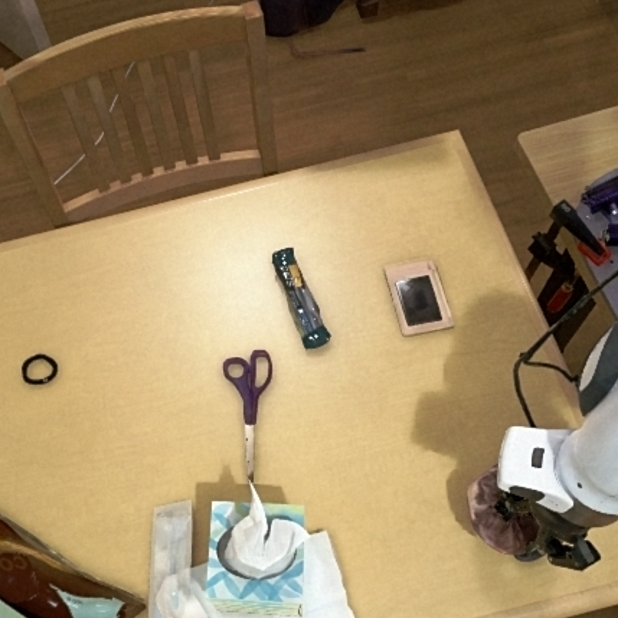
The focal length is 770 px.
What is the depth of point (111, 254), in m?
1.223
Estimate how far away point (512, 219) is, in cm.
207.5
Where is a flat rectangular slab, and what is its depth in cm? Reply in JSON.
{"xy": [431, 316], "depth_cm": 111.7}
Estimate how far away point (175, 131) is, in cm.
229.1
